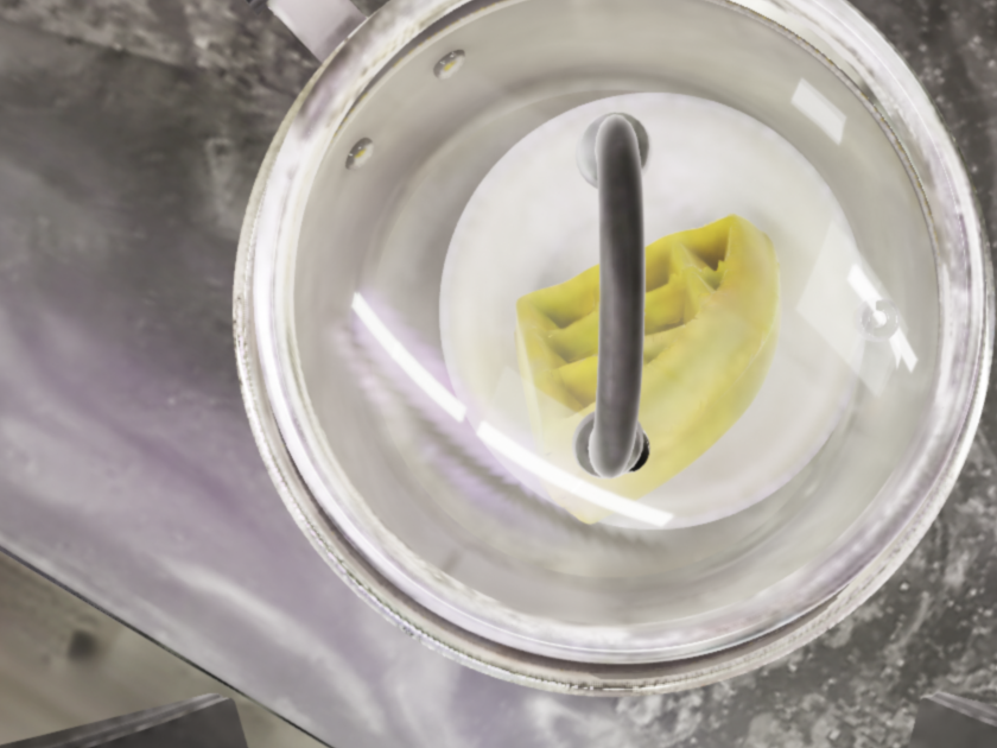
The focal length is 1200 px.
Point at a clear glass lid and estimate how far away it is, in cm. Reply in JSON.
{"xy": [734, 198], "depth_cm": 25.7}
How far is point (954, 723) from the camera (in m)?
0.116
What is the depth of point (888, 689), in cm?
38.8
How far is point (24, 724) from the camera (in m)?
1.473
